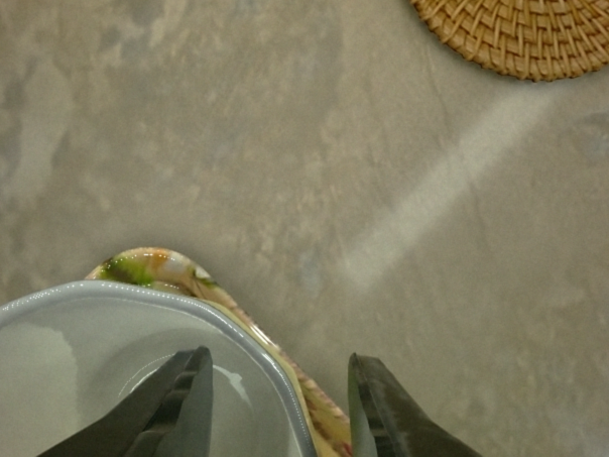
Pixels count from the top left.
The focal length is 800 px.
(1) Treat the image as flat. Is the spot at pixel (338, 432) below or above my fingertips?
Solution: below
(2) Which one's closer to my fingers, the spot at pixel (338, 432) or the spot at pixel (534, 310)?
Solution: the spot at pixel (338, 432)
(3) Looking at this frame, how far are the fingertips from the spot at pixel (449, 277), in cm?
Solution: 14 cm
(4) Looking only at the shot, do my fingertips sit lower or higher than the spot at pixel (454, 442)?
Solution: higher
